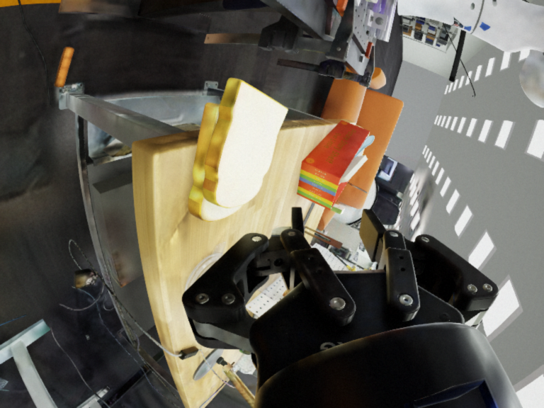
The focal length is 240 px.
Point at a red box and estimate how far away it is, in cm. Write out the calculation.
Location: (339, 149)
Edges: (309, 153), (346, 169)
Size in pixels = sqrt((346 - 309)^2 + (169 - 153)^2) = 40 px
Actual size ≈ 9.4 cm
Depth = focal length * actual size / size in pixels = 240 * 9.4 / 40 = 56.4 cm
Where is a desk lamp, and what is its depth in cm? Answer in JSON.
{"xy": [229, 372], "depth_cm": 61.3}
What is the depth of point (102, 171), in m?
0.66
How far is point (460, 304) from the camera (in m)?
0.07
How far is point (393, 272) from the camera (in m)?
0.08
